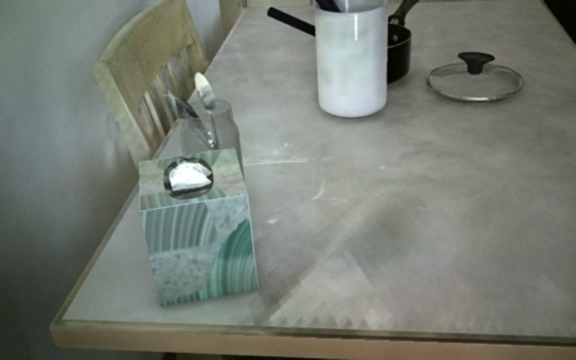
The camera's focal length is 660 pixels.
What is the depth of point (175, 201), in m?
0.685
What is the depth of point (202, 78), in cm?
86.6
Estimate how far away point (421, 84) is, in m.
1.232
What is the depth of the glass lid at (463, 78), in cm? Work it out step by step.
Physical size ~ 16.8 cm
Edge pixels: (426, 78), (521, 78)
Size in the image = 521 - 426 = 95 px
Depth = focal length * physical size / size in the image = 660 * 16.8 / 95 = 116.7 cm
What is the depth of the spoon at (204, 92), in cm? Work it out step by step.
Physical size ~ 5.4 cm
Edge pixels: (195, 74), (214, 111)
Size in the image = sqrt((214 - 195)**2 + (111 - 74)**2) = 42 px
Depth = focal length * physical size / size in the image = 660 * 5.4 / 42 = 84.9 cm
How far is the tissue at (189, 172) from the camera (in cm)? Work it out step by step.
Physical size ~ 2.9 cm
Edge pixels: (188, 162), (191, 187)
Size in the image = sqrt((191 - 188)**2 + (187 - 162)**2) = 25 px
Depth = focal length * physical size / size in the image = 660 * 2.9 / 25 = 76.6 cm
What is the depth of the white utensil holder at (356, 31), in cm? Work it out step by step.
Physical size ~ 11.6 cm
Edge pixels: (316, 59), (386, 59)
Size in the image = 386 - 316 = 70 px
Depth = focal length * physical size / size in the image = 660 * 11.6 / 70 = 109.4 cm
